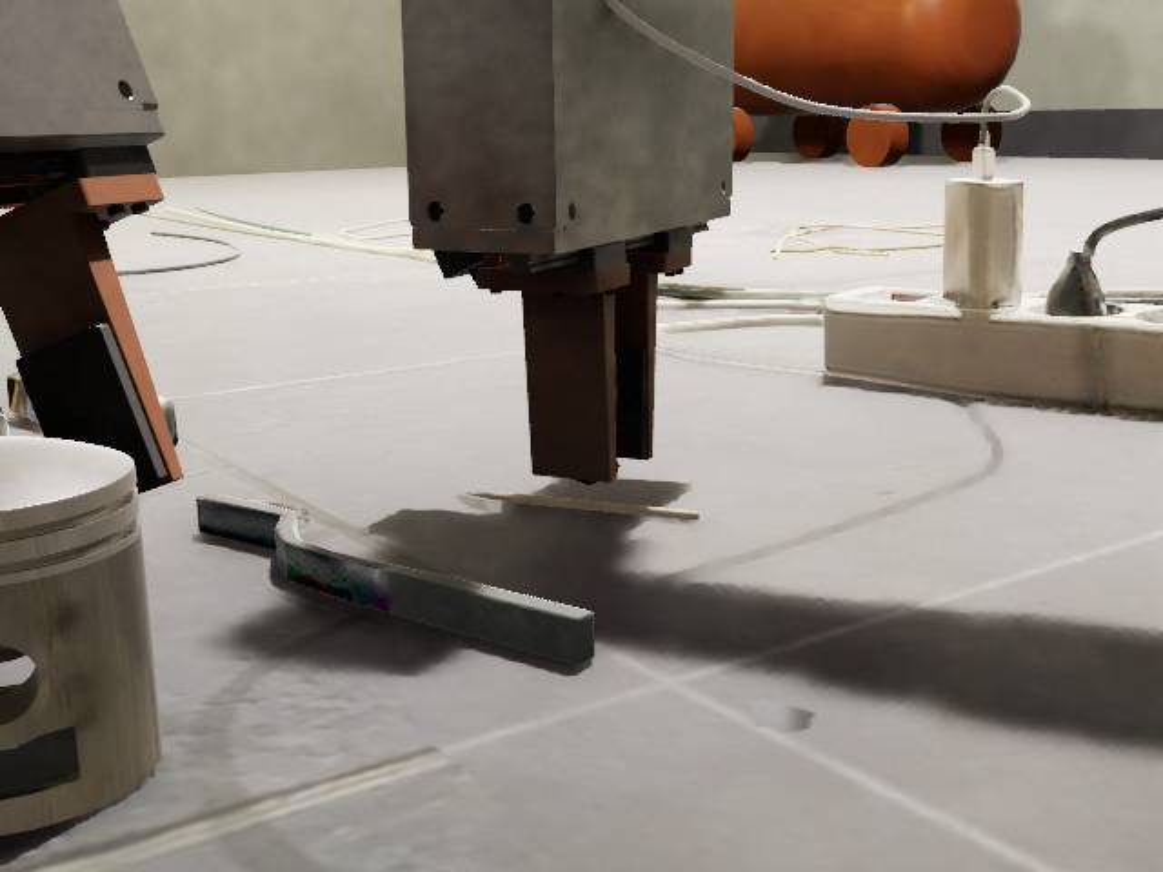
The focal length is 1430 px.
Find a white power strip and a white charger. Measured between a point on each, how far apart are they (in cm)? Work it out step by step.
White power strip: at (945, 353), depth ≈ 62.3 cm
White charger: at (989, 231), depth ≈ 61.2 cm
Difference across the image ≈ 5.4 cm
Depth difference = 62.3 − 61.2 = 1.1 cm
Total distance = √(difference across the image² + depth difference²) = √(5.4² + 1.1²) = 5.5 cm
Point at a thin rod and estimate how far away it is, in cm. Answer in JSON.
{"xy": [540, 500], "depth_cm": 46.3}
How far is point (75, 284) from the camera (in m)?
0.305
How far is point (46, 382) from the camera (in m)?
0.309
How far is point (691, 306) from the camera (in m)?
0.901
